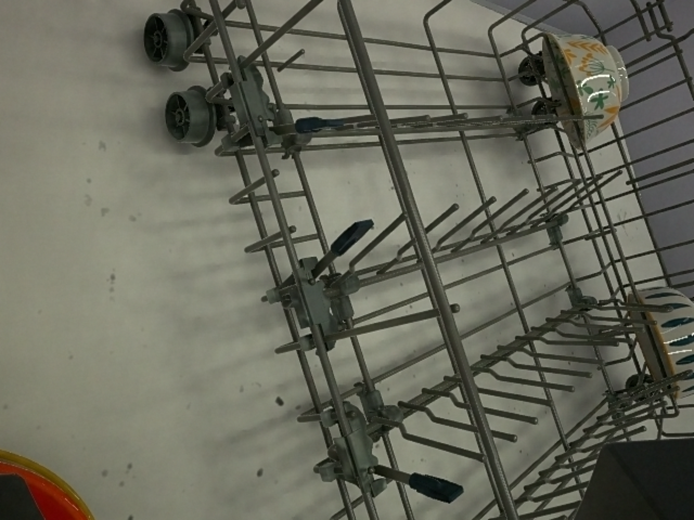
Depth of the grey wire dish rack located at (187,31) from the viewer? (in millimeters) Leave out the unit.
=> 341
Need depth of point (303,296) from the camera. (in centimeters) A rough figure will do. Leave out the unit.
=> 29
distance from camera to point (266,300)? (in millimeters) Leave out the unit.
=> 322
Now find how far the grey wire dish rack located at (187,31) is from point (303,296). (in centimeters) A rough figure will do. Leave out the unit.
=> 17
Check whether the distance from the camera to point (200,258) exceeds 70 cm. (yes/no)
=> No
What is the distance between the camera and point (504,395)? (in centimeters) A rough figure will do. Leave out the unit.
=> 36
